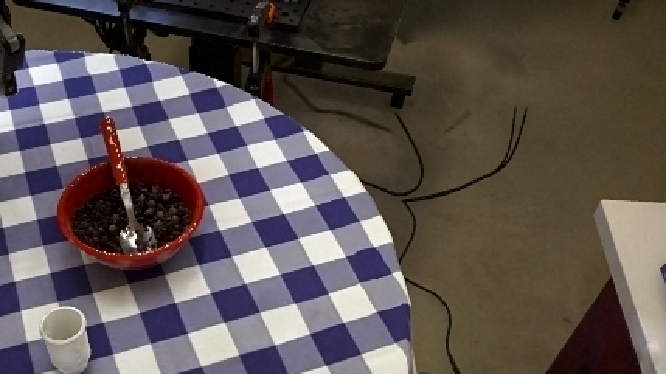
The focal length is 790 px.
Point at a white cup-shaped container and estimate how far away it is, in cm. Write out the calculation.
Pixel: (65, 331)
Edge pixels: (46, 343), (88, 338)
Span in pixels = √((88 − 46)² + (343 − 338)²) = 42 px
True span ≈ 4.0 cm
Distance = focal length × true span / span in pixels = 790 × 4.0 / 42 = 75.2 cm
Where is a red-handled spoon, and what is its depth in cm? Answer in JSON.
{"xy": [117, 168], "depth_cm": 92.1}
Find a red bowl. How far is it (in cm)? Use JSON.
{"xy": [151, 174], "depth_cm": 94.5}
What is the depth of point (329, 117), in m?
2.246
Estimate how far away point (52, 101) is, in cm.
109.0
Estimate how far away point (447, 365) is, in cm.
171.3
